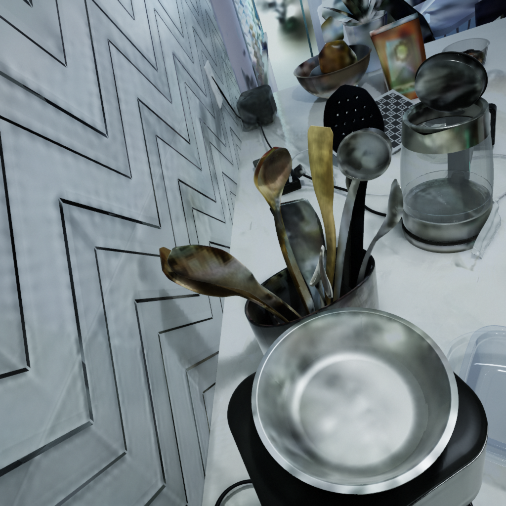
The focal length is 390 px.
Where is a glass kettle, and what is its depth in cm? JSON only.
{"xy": [444, 193], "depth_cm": 63.2}
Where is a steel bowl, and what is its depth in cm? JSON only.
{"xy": [374, 422], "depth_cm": 27.4}
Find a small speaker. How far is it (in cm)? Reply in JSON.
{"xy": [262, 95], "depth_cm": 133.9}
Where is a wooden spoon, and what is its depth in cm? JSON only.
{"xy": [235, 272], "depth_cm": 47.5}
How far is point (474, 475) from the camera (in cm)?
26.0
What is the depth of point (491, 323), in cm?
57.4
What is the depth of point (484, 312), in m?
0.59
